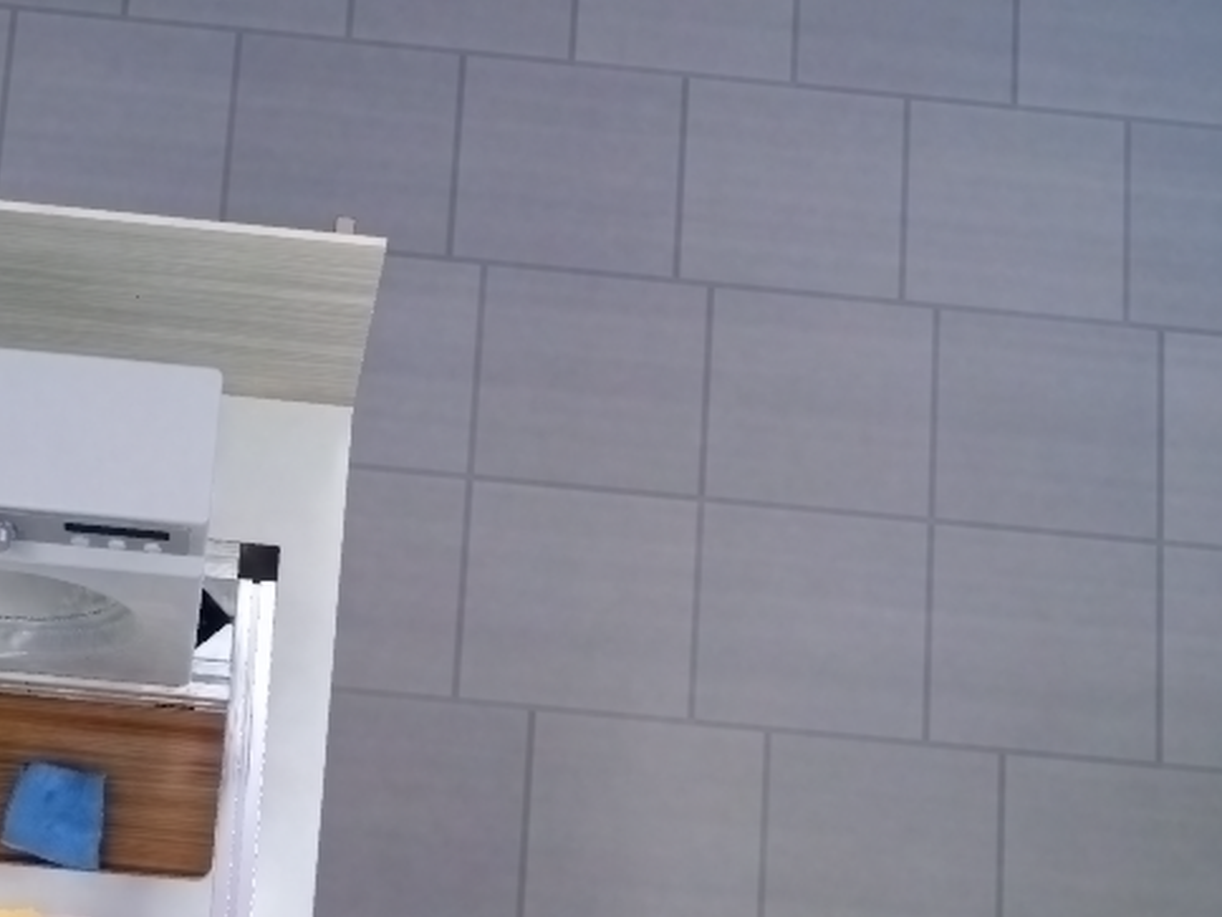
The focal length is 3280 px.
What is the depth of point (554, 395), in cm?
431.9
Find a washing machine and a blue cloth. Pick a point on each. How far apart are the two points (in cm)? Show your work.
Washing machine: pixel (142, 433), depth ≈ 282.1 cm
Blue cloth: pixel (41, 819), depth ≈ 321.2 cm
Offset across the image ≈ 36.6 cm
Depth offset = 321.2 - 282.1 = 39.1 cm
Straight-line distance = sqrt(offset across the image^2 + depth offset^2) = sqrt(36.6^2 + 39.1^2) = 53.6 cm
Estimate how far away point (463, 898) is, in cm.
412.4
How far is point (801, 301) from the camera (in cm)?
437.8
